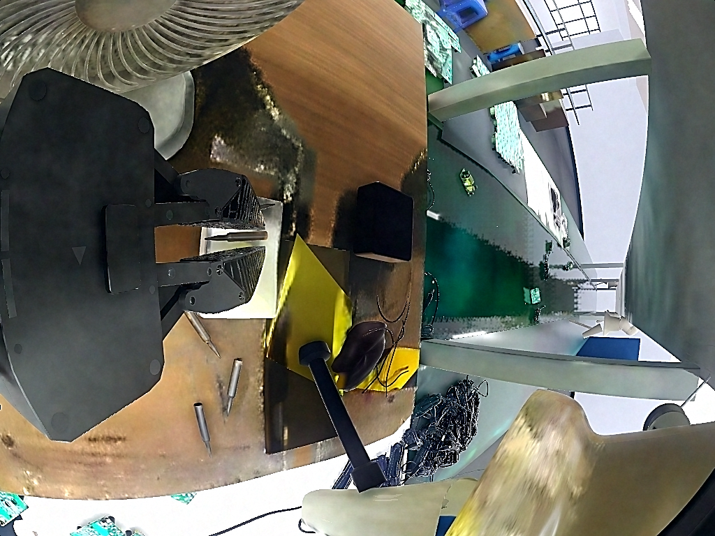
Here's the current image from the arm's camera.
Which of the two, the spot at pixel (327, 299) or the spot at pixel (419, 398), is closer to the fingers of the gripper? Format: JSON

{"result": "spot at pixel (327, 299)"}

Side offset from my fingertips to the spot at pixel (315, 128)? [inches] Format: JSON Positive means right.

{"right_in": 0.7}

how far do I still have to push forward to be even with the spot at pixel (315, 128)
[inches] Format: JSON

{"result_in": 3.0}

